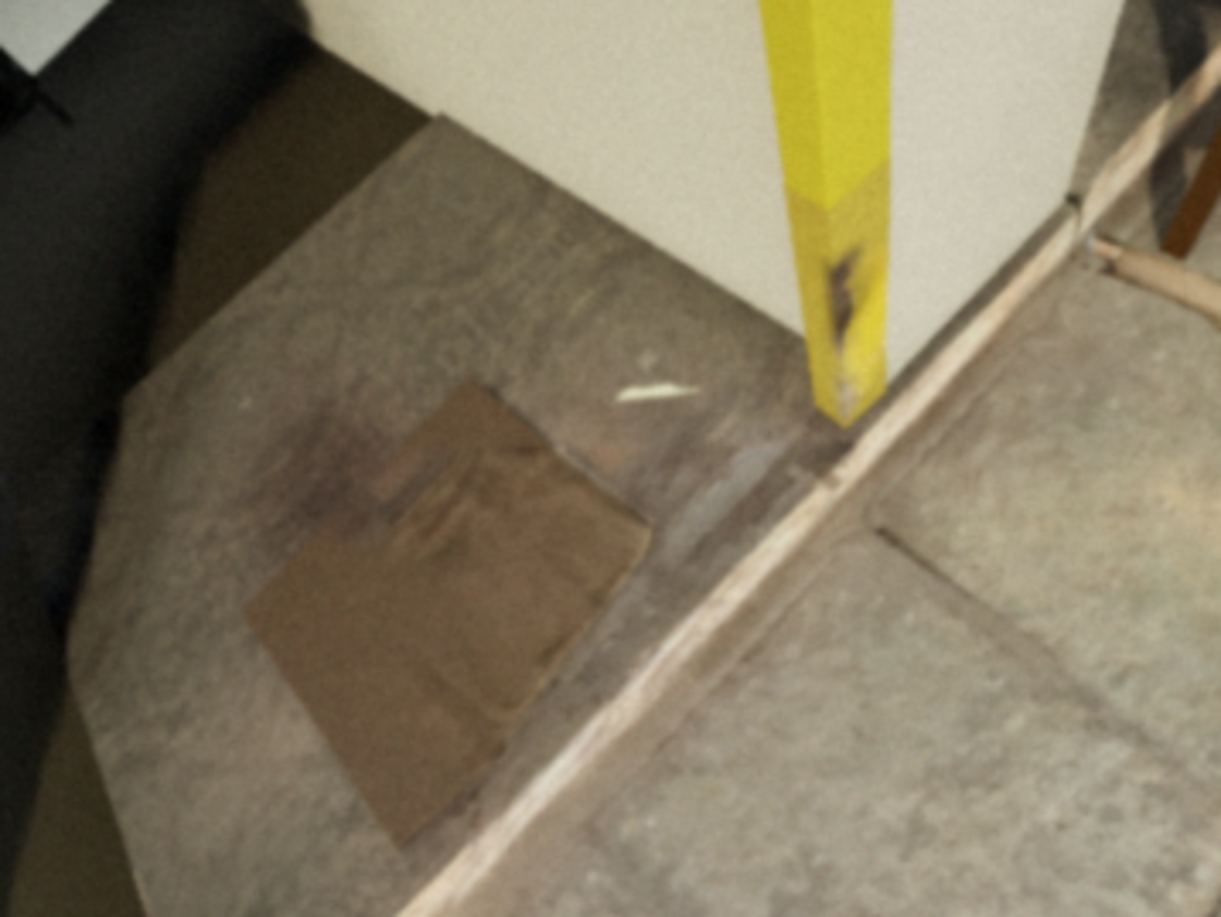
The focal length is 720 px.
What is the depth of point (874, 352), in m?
0.990
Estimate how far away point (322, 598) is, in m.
1.324
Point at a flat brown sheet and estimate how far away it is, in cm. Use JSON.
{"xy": [441, 635], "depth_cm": 121.3}
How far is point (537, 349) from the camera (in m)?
1.364
